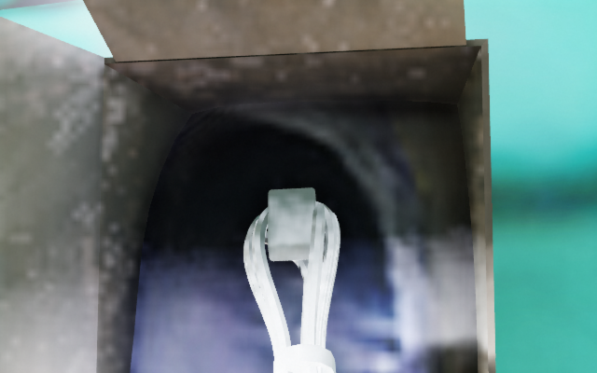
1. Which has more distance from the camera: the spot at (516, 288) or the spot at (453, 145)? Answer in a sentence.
The spot at (516, 288) is deeper.
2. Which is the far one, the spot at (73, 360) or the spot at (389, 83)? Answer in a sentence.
The spot at (389, 83) is the farther one.
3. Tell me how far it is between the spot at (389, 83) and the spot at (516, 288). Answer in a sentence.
I'd say 257 millimetres.
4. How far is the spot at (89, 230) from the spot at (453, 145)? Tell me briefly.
106 millimetres
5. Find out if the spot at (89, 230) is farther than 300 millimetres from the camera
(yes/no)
no
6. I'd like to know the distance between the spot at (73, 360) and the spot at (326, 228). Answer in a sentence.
The distance is about 66 millimetres.
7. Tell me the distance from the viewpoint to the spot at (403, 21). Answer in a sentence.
The camera is 137 millimetres from the spot at (403, 21).
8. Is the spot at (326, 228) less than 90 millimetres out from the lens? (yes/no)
no
